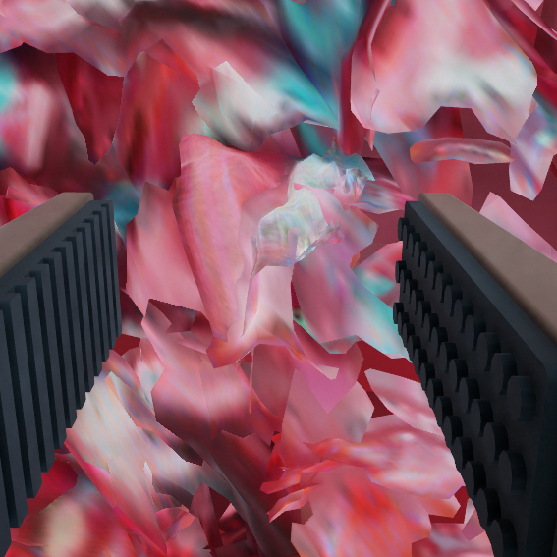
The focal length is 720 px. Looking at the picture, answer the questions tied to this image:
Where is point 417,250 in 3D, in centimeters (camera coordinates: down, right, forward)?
(-0.3, 1.6, 8.5)

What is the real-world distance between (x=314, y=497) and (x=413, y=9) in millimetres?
88

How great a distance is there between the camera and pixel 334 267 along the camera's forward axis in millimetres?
121

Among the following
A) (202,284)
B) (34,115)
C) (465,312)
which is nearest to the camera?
(465,312)

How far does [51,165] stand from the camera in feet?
0.44

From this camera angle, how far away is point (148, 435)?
0.458ft

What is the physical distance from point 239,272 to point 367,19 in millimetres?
44

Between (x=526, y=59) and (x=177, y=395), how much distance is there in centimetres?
8.3

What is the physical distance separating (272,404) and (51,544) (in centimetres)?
5.0

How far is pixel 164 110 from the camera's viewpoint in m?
0.13

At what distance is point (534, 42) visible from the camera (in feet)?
0.43

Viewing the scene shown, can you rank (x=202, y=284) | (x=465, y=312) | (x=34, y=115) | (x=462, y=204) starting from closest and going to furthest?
1. (x=465, y=312)
2. (x=462, y=204)
3. (x=202, y=284)
4. (x=34, y=115)

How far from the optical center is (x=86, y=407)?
0.452 ft

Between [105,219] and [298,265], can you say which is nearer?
[105,219]

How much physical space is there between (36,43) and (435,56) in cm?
6.4

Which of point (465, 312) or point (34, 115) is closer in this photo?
point (465, 312)

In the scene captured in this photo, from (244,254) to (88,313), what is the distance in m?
0.04

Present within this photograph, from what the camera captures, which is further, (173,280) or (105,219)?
(173,280)

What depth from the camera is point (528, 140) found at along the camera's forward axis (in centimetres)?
11.9

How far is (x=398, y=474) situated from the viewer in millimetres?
139

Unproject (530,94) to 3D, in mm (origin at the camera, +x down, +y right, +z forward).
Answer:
(-29, 40, 115)

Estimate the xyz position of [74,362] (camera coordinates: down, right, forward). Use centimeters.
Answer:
(0.9, -2.2, 7.9)

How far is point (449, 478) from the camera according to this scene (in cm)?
14.3
